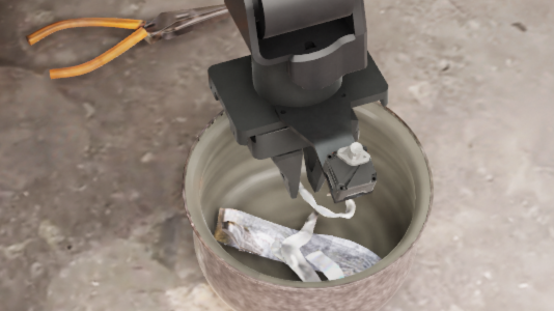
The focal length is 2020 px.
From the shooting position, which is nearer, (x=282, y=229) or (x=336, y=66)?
(x=336, y=66)

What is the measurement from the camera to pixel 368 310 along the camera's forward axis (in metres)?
1.345

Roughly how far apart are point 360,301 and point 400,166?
0.353 feet

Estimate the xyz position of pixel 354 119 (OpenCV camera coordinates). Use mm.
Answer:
(49, -23, 1279)

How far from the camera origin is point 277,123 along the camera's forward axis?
49.44 inches

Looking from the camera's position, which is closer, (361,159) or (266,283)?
(361,159)

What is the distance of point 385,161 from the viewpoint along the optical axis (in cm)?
140.5

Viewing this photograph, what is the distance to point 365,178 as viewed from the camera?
1.209 m

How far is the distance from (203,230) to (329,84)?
0.143 m

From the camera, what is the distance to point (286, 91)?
1252 mm

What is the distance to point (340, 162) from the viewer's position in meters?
1.211

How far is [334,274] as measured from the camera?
4.530ft

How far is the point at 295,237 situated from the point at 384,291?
8.3 cm

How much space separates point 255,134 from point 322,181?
3.80 inches

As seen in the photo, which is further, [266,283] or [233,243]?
[233,243]

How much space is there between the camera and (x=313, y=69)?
1231mm

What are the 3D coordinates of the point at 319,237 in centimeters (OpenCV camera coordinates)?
(2.9, 5.7, 140.7)
